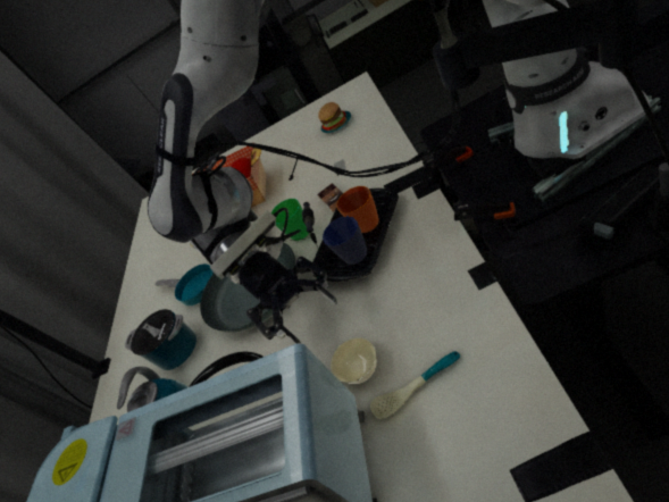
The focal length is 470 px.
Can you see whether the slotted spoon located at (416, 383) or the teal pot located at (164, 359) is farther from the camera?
The teal pot
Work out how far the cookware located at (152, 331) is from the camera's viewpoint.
98.0 cm
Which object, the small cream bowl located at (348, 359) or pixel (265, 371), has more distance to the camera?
The small cream bowl located at (348, 359)
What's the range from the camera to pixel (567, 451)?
57.9 cm
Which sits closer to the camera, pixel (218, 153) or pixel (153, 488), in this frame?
Pixel (153, 488)
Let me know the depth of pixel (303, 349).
62.5 cm
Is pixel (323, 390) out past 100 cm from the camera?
No
